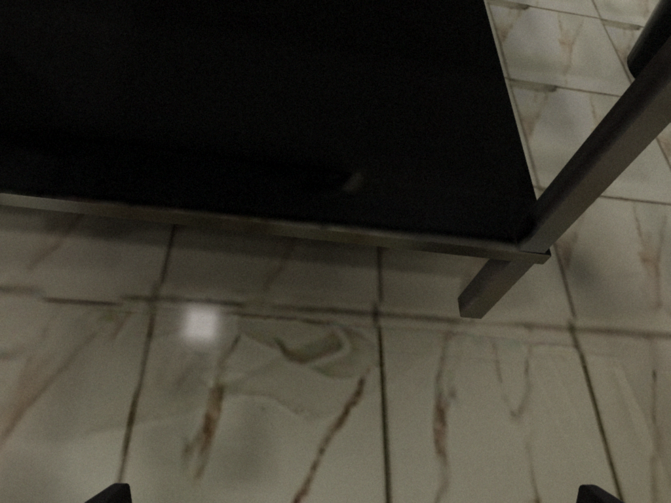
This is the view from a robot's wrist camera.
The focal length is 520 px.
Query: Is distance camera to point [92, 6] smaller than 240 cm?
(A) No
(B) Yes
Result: B
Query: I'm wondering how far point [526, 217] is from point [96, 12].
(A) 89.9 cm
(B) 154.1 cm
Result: A
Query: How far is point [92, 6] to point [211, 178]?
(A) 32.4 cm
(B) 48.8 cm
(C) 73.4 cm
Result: B
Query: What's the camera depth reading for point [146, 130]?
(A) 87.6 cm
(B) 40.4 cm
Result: A
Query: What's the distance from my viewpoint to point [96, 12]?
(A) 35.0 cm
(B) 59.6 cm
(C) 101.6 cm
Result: C
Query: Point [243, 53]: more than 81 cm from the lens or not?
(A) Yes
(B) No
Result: A
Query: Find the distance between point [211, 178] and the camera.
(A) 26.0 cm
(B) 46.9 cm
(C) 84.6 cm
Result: C
